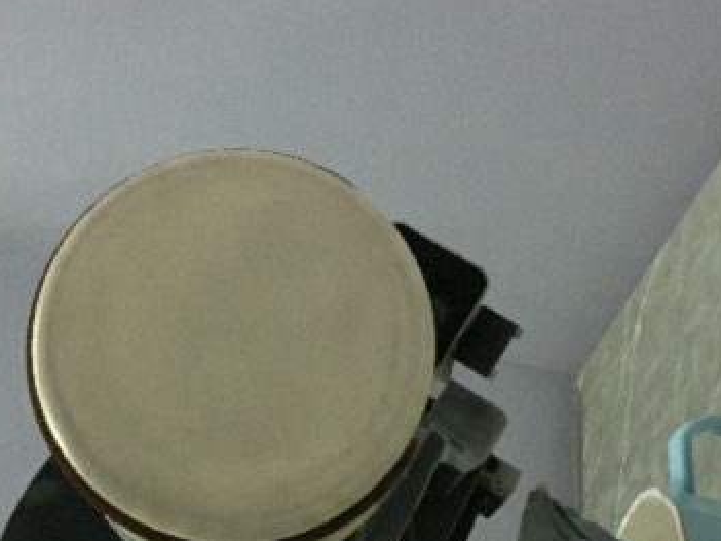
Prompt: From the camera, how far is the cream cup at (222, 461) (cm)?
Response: About 14.3cm.

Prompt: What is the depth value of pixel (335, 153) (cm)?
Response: About 77.7cm from the camera.

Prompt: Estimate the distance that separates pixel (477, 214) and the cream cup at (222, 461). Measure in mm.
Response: That's roughly 678mm.

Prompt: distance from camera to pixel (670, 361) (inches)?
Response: It's roughly 28.6in from the lens.

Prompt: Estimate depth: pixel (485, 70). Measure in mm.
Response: Depth: 687mm.

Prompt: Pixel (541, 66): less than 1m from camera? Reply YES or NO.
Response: YES

